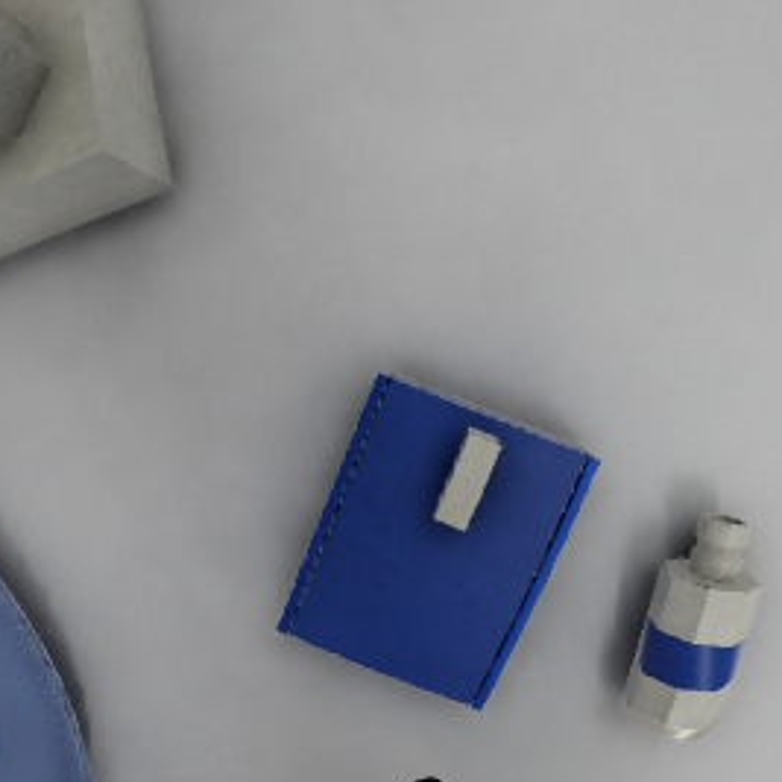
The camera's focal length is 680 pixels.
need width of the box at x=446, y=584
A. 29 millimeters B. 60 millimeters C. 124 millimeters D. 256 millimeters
B
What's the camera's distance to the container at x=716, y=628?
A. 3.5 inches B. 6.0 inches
B
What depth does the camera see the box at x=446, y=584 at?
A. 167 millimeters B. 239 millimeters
A
